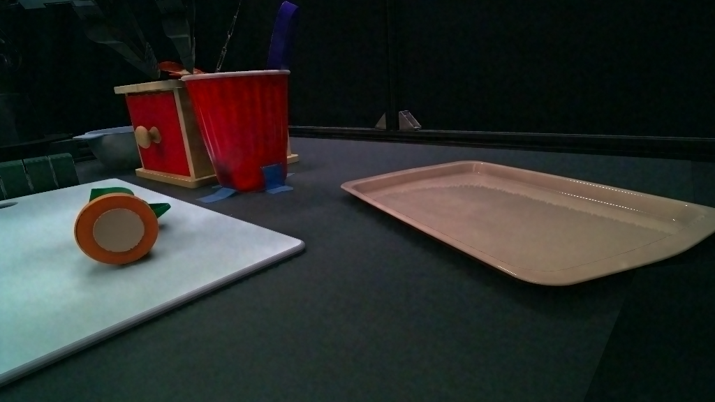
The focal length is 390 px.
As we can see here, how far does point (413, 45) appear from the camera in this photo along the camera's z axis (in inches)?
22.42

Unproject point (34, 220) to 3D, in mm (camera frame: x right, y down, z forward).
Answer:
(-266, 16, 323)

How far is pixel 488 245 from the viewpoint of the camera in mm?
218

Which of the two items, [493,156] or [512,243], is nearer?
[512,243]

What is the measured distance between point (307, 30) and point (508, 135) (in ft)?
1.378

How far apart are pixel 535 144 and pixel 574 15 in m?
0.143

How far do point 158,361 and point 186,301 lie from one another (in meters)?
0.040

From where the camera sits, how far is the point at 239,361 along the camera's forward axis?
0.144 meters

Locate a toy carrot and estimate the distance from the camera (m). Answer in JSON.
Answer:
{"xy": [115, 233], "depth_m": 0.213}

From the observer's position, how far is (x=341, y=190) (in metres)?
0.362

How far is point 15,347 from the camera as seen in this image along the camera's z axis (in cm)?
15.4

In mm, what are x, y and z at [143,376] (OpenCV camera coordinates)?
(-77, 63, 141)

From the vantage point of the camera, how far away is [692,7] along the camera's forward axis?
36.5 cm

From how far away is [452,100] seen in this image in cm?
55.2

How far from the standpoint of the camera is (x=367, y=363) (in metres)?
0.138

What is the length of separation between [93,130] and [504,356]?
3.146 ft

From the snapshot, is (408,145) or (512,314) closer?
(512,314)

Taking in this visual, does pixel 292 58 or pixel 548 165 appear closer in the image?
pixel 548 165

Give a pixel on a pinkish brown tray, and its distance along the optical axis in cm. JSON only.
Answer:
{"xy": [500, 216], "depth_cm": 25.7}
